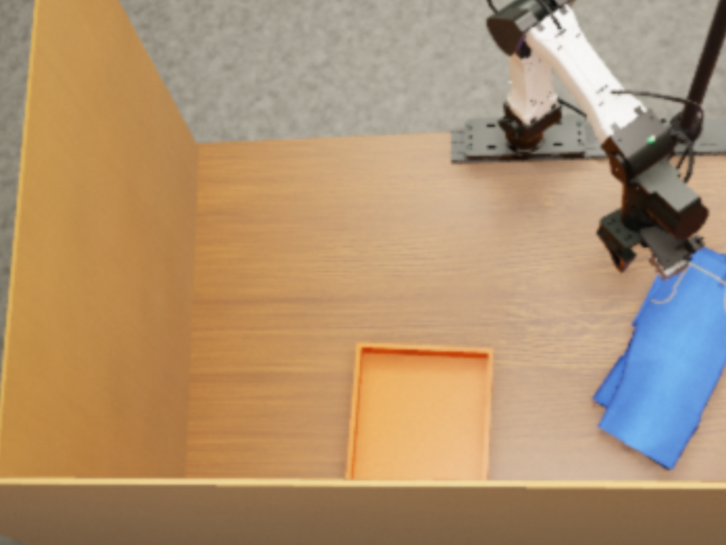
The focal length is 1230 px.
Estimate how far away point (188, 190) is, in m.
2.134
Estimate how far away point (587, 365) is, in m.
1.983
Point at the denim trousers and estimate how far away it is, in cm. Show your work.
Location: (645, 385)
Opposite edges: (632, 326), (721, 373)
Apparent span = √((721 - 632)² + (373 - 326)²) = 101 px
Physical span ≈ 15.4 cm
Depth = focal length · physical span / apparent span = 1230 · 15.4 / 101 = 187.5 cm
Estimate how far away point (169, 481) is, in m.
0.933
